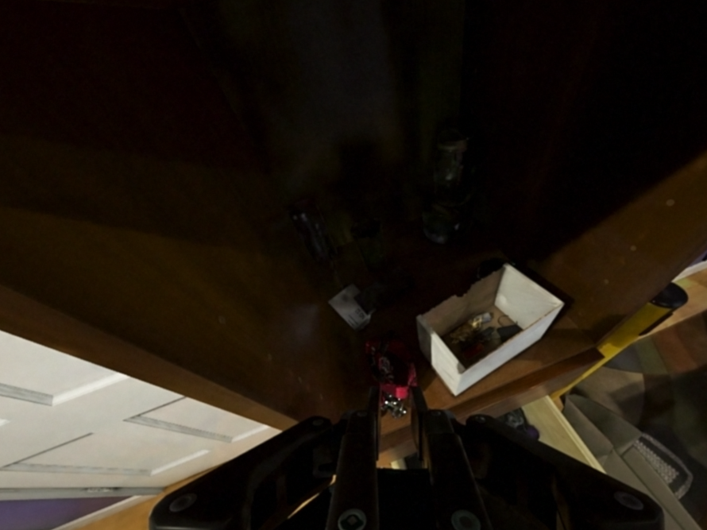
What is the distance between the dark rounded container seen at (440, 216) and the pink collar seen at (375, 346), measured point to point?
Answer: 10.1 in
How far should the jaws open to grab the jar seen at (450, 145)?
Answer: 2.6 in
Report the depth value at the jar seen at (450, 145).
Answer: 14.4 in
Between the pink collar seen at (375, 346) and the glass seen at (361, 230), which is nearer the lens?
Answer: the pink collar
